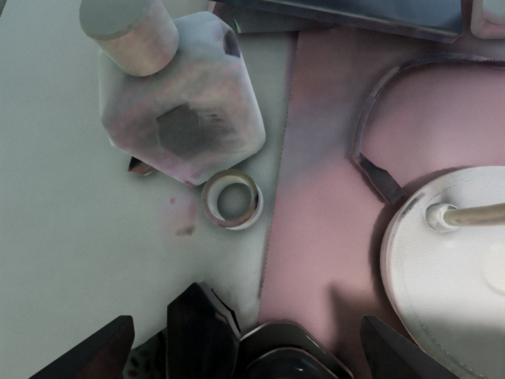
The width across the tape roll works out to 3.8 cm.
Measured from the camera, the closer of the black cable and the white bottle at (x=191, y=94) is the white bottle.
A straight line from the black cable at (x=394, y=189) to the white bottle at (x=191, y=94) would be 10.9 cm long.
